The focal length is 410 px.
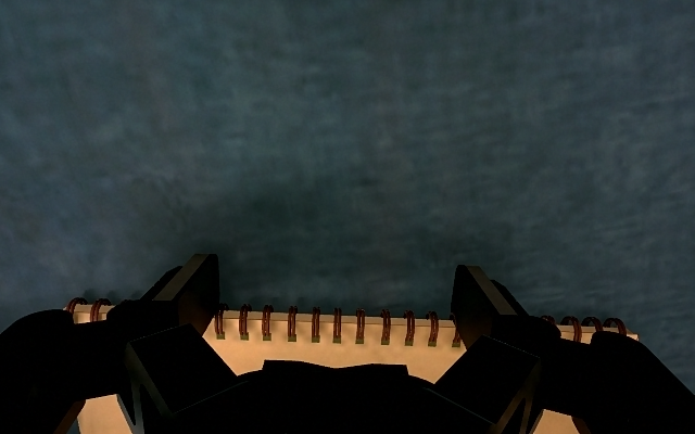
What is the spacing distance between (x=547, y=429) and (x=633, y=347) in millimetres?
81

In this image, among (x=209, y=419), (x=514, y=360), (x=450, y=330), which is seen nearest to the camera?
(x=209, y=419)

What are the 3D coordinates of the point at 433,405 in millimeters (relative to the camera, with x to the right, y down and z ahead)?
(14, 30, 65)

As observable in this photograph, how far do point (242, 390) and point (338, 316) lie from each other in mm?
79

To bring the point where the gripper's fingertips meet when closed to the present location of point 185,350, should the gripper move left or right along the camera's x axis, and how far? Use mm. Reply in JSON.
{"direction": "left", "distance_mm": 28}

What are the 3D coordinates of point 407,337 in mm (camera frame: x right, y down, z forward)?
(21, 43, 145)

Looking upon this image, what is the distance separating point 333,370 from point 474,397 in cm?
2.9

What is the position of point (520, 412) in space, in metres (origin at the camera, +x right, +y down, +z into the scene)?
(0.035, 0.040, 0.084)

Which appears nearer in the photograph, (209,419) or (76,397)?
(209,419)

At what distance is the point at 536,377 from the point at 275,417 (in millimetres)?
57

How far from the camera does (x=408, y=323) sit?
14.4cm

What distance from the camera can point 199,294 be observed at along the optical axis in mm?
127

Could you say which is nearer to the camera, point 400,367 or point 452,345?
point 400,367

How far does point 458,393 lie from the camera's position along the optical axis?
7.2 centimetres

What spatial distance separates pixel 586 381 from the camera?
0.098 m

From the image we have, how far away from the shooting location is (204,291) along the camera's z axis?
132mm

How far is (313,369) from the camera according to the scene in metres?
0.087

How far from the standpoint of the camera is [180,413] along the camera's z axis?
61 millimetres

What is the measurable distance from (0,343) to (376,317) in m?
0.107

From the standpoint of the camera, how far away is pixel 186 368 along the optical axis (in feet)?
0.244

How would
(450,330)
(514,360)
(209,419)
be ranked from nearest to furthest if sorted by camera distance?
(209,419), (514,360), (450,330)

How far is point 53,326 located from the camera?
0.307 feet

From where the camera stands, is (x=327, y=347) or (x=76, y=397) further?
(x=327, y=347)

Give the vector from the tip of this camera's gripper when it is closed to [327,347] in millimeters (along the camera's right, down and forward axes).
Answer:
(-3, 25, -7)

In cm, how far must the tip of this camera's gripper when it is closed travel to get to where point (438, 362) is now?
4.9
